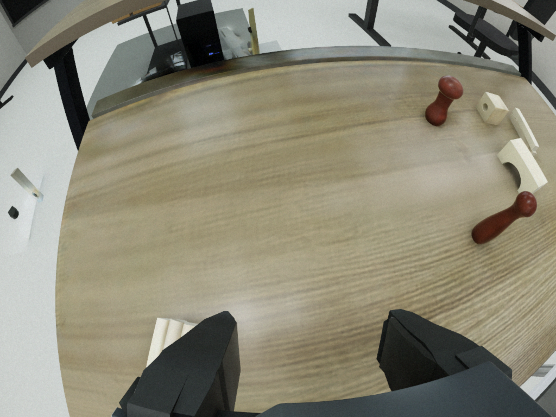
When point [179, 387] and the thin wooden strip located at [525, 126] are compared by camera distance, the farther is the thin wooden strip located at [525, 126].
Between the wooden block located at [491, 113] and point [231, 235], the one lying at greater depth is the wooden block located at [491, 113].
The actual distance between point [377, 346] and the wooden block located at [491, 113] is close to 29.3 cm.
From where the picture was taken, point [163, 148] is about 22.5 cm away.
